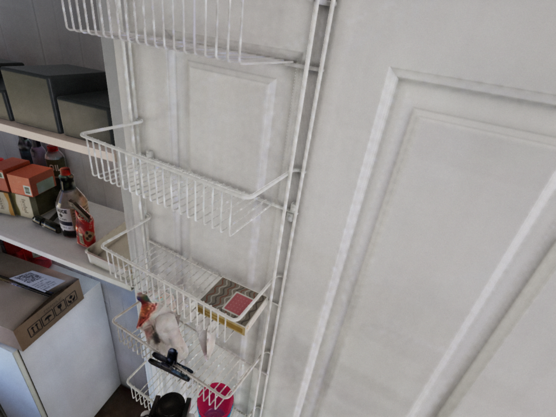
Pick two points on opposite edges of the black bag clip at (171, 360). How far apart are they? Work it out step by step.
Physical size ≈ 8.1 cm
Edges: (153, 352), (193, 371)
Size in pixels = √((193 - 153)² + (371 - 352)²) = 44 px
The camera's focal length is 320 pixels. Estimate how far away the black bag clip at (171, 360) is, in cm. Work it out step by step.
Depth = focal length × physical size / size in pixels = 320 × 8.1 / 44 = 58.9 cm
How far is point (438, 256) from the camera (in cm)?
39.1
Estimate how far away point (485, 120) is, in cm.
31.9
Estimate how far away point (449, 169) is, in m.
0.35
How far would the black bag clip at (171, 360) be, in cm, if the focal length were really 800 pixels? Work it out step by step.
Depth = focal length × physical size / size in pixels = 800 × 8.1 / 44 = 147.3 cm
